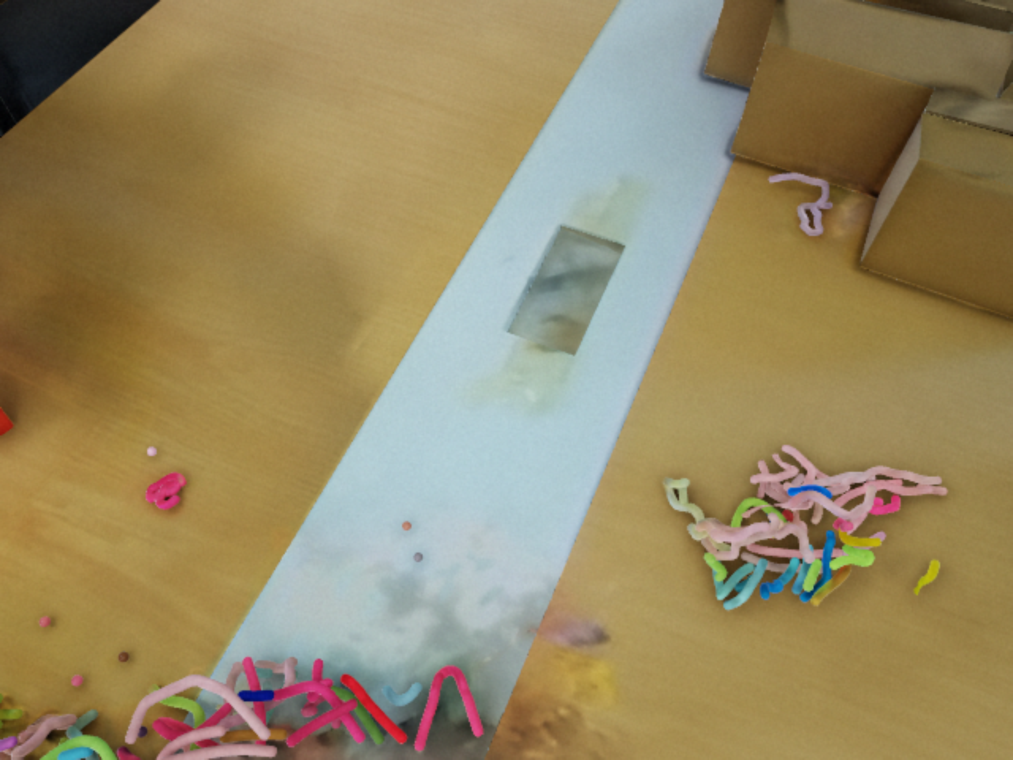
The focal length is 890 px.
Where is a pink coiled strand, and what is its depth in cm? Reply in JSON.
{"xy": [166, 485], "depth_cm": 68.8}
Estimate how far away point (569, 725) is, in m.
0.606
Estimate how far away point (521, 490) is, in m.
0.709
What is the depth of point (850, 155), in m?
0.899
